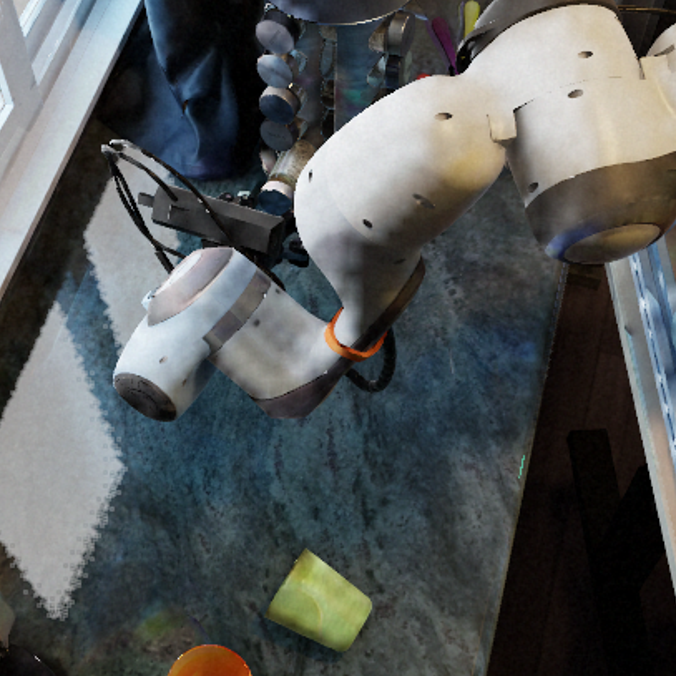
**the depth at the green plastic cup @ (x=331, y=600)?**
1.14m.

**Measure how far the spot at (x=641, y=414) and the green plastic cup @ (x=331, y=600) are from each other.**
0.43m.

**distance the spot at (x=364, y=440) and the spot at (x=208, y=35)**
0.54m.

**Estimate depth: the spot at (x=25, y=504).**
1.26m.

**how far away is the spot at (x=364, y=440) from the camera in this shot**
1.30m.

